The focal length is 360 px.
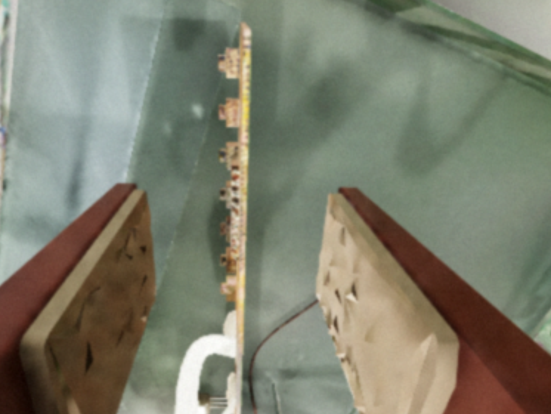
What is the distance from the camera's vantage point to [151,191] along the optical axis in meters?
0.093

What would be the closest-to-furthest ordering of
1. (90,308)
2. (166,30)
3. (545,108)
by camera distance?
(90,308) → (166,30) → (545,108)

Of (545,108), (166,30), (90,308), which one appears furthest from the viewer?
(545,108)

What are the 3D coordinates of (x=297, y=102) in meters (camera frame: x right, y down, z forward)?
(0.005, -0.026, 0.092)

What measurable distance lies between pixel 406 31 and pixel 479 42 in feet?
0.051

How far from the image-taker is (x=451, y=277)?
0.040 m

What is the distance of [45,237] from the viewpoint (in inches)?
3.76

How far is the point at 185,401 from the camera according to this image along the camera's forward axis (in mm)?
88

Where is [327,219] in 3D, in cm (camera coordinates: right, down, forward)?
(0.9, 0.2, 6.5)

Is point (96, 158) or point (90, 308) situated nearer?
point (90, 308)

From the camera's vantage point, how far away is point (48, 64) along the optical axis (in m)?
0.081

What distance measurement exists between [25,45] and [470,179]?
0.388 ft

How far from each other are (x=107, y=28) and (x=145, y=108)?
18 millimetres

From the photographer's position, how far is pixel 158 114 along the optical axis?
8.7cm

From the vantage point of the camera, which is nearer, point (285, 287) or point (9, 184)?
point (9, 184)

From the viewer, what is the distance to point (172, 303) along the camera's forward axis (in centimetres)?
10.8

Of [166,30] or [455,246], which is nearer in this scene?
[166,30]

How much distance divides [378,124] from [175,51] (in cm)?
5.4

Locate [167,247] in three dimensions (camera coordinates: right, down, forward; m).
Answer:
(-0.031, 0.012, 0.099)

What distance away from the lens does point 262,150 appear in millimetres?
95

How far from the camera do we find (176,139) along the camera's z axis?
0.089m

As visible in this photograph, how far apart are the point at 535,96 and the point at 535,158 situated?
0.057 ft

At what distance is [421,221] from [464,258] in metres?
0.021
